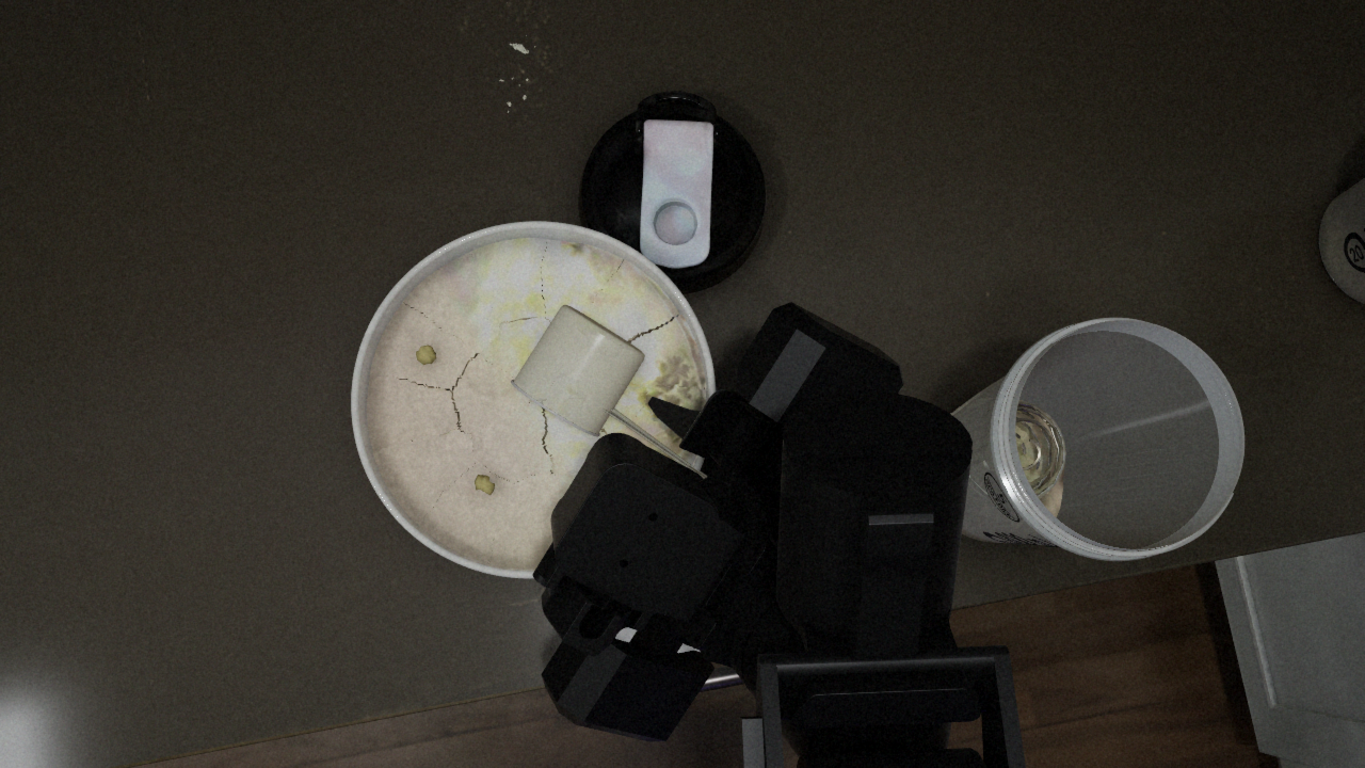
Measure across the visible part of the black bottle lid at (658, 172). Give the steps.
True span ≈ 9.5 cm
Edge pixels: (603, 135), (759, 239)
Span in the image = √((759 − 603)² + (239 − 135)²) = 187 px
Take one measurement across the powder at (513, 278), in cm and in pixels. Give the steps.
True span ≈ 3.8 cm
Edge pixels: (507, 240), (521, 319)
Span in the image = √((521 − 507)² + (319 − 240)²) = 80 px
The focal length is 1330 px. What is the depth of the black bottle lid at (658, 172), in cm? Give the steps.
Depth = focal length × true span ÷ span in the image = 1330 × 9.5 ÷ 187 = 67.6 cm
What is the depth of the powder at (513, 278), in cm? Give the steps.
Depth = focal length × true span ÷ span in the image = 1330 × 3.8 ÷ 80 = 63.2 cm
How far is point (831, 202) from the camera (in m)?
0.70
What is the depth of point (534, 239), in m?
0.63
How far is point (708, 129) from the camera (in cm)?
64.9
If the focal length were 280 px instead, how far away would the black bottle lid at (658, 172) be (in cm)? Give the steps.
Depth = focal length × true span ÷ span in the image = 280 × 9.5 ÷ 187 = 14.2 cm
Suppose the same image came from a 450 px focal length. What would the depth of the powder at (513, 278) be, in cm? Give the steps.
Depth = focal length × true span ÷ span in the image = 450 × 3.8 ÷ 80 = 21.4 cm
